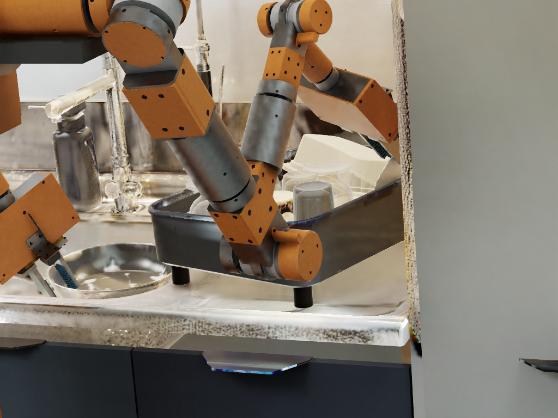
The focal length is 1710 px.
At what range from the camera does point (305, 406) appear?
7.534 feet

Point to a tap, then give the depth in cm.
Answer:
(123,180), 276.9 cm

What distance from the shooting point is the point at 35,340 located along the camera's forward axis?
95.46 inches

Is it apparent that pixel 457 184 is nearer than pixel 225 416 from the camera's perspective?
Yes

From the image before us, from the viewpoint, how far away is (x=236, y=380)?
7.616 feet

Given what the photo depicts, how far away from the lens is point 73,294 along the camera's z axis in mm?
2531

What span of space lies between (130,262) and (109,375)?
0.343 metres

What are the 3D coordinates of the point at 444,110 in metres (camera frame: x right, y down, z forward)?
(0.204, -0.121, 2.103)

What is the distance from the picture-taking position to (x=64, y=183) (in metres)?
2.792

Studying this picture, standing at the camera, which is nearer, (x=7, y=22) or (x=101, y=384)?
(x=7, y=22)

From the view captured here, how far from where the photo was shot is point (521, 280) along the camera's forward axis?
7.000ft

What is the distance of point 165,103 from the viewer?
1.856 m

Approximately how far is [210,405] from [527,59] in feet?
2.191

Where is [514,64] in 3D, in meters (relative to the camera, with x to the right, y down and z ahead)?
(0.283, -0.174, 2.056)

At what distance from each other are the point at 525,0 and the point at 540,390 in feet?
1.640

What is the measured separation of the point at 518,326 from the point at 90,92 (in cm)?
83.7

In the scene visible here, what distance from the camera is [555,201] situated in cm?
208.9

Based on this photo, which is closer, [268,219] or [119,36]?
[119,36]
